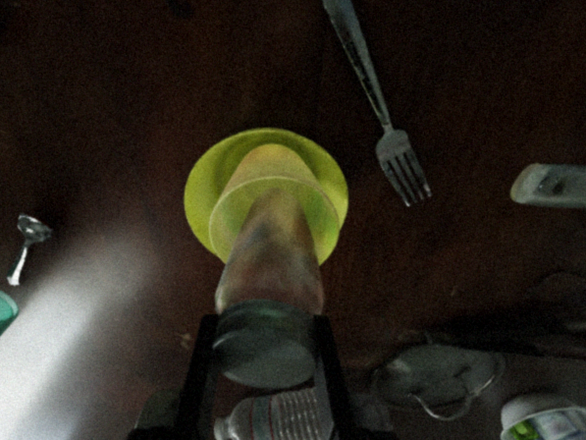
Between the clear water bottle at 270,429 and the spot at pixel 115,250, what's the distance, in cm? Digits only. 33.0
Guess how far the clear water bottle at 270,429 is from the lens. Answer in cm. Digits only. 39.8
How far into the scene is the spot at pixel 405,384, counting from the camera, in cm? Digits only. 43.5
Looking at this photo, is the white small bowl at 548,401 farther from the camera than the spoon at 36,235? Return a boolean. True
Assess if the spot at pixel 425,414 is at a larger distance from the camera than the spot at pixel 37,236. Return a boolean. True
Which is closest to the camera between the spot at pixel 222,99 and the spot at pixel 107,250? spot at pixel 222,99
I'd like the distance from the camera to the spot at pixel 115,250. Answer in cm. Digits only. 26.1
